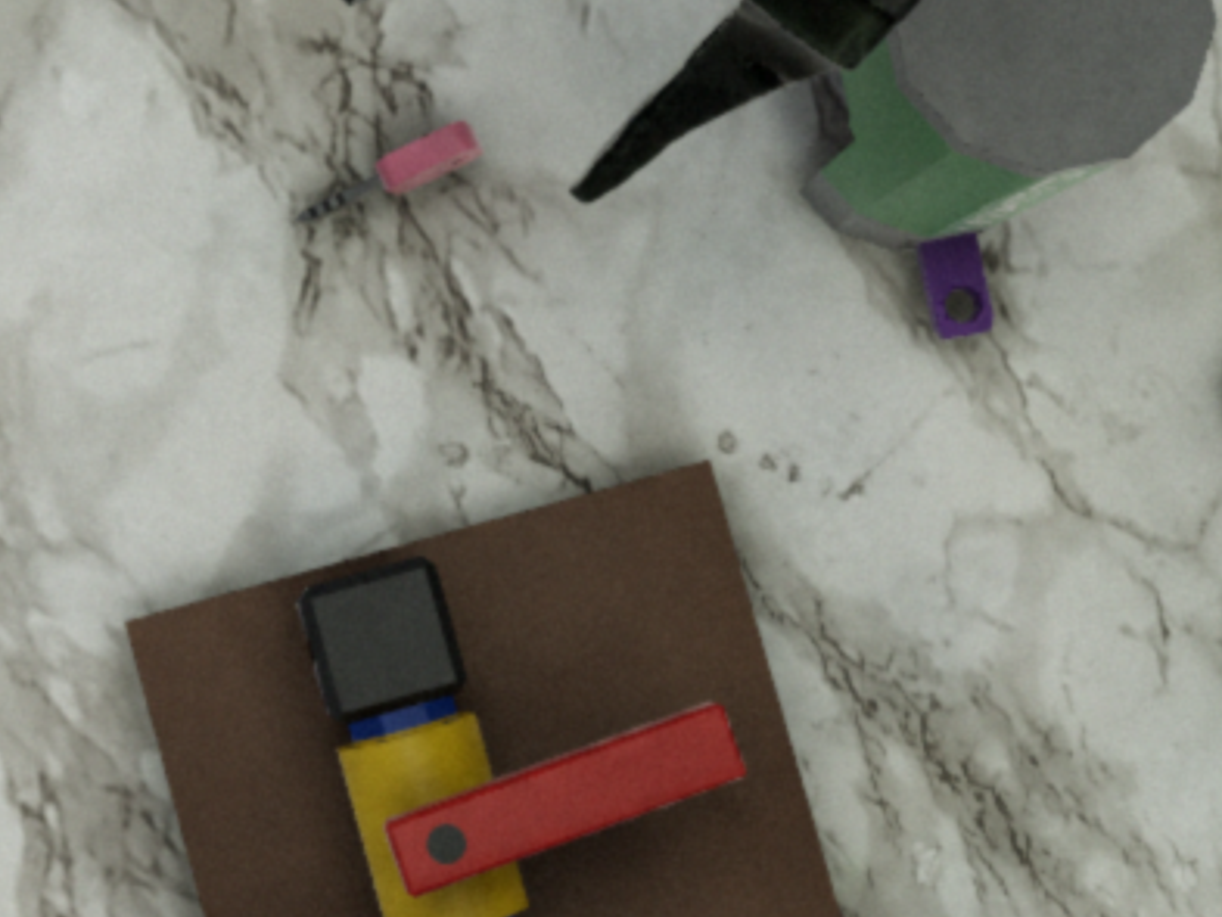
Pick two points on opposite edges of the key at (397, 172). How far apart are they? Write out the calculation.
Physical span ≈ 5.2 cm
Edges: (298, 222), (475, 134)
Span in the image = √((475 - 298)² + (222 - 134)²) = 198 px
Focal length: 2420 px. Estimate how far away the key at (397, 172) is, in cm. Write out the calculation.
Depth = focal length · physical span / span in the image = 2420 · 5.2 / 198 = 63.6 cm
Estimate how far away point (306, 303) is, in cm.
63.9
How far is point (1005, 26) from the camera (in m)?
0.53
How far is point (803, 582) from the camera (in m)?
0.64
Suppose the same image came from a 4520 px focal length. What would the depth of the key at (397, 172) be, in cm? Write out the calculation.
Depth = focal length · physical span / span in the image = 4520 · 5.2 / 198 = 118.7 cm
